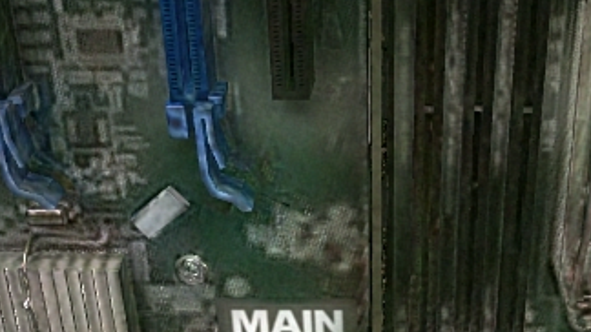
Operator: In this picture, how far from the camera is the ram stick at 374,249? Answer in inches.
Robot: 7.7 inches
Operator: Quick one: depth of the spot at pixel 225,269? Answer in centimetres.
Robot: 23.9 centimetres
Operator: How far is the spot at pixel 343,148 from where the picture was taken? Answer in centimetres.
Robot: 22.2 centimetres
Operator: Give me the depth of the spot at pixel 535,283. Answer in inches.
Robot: 9.2 inches
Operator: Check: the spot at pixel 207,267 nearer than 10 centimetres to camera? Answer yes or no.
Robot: no
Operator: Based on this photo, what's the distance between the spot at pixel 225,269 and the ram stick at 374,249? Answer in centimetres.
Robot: 5.5 centimetres
